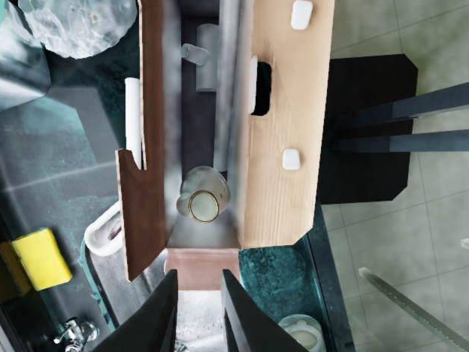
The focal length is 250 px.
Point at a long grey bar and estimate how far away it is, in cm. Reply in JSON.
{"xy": [234, 3], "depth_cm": 29.5}
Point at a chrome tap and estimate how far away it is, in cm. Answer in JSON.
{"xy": [76, 332], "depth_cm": 49.6}
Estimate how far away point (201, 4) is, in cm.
38.2
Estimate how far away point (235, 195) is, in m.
0.338
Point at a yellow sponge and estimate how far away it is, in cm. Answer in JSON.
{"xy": [52, 266], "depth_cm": 48.6}
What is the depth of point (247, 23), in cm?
25.9
